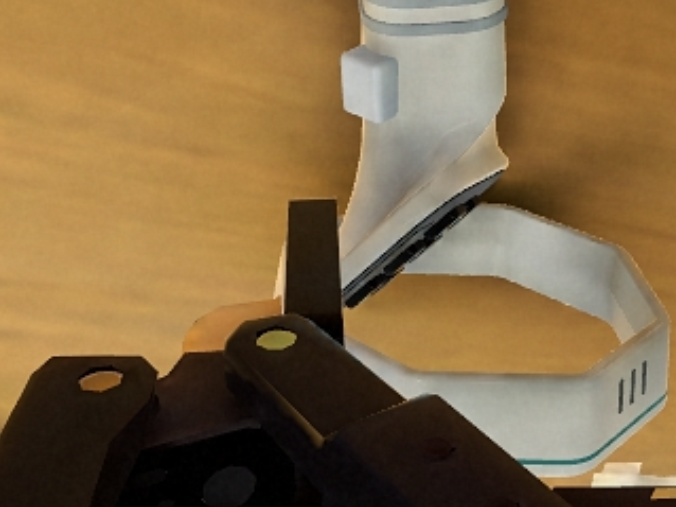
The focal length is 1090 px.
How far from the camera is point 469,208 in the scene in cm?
26.7

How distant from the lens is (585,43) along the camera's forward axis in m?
0.268

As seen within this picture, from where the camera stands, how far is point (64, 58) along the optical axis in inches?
10.41

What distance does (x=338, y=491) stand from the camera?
10.0 centimetres

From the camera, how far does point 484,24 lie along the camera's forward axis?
226mm

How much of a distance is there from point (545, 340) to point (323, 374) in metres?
0.226

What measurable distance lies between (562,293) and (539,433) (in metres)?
0.075

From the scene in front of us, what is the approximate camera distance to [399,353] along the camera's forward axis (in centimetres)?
32.9

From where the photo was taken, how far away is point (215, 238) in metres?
0.300

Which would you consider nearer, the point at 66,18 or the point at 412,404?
the point at 412,404

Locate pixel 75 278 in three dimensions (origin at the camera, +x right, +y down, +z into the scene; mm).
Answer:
(-74, 7, 307)

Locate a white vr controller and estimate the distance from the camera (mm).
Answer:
[429, 83], 232 mm

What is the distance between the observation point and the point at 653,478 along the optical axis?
36.7cm

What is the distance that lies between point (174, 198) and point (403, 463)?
207 mm

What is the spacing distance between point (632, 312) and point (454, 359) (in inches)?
3.23

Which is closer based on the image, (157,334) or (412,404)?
(412,404)

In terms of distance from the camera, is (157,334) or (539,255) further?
(157,334)

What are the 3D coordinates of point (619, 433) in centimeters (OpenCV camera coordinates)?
(6.0, 3.8, 23.3)
